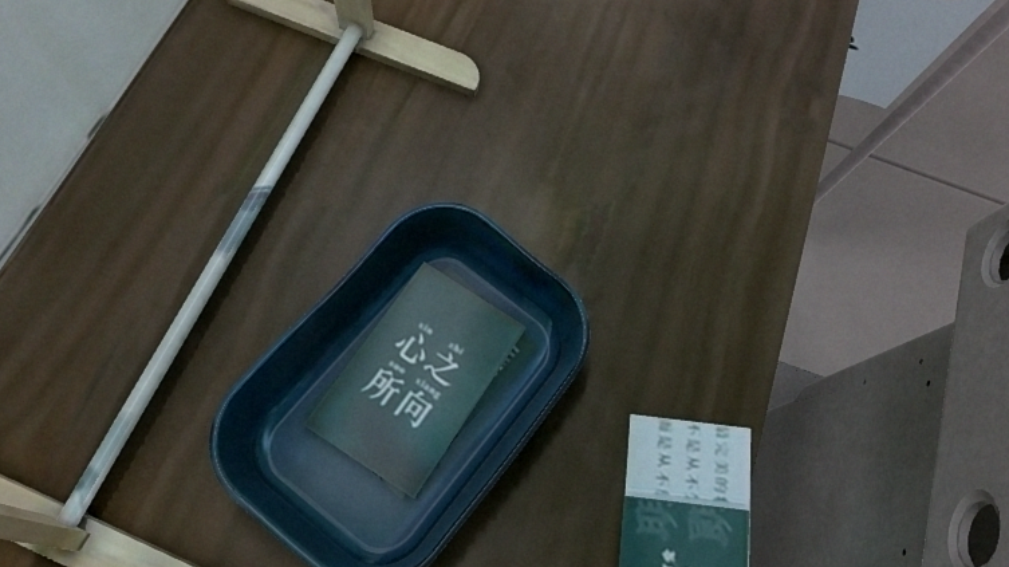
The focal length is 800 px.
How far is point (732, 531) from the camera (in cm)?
58.3
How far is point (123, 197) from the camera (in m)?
0.614
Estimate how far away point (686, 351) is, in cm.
63.2
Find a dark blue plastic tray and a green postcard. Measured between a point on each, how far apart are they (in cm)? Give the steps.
Dark blue plastic tray: at (353, 512), depth ~ 55.3 cm
Green postcard: at (520, 347), depth ~ 60.8 cm
Offset in the image plane ~ 15.4 cm
Depth offset = 60.8 - 55.3 = 5.5 cm
Total distance = sqrt(offset in the image plane**2 + depth offset**2) = sqrt(15.4**2 + 5.5**2) = 16.4 cm
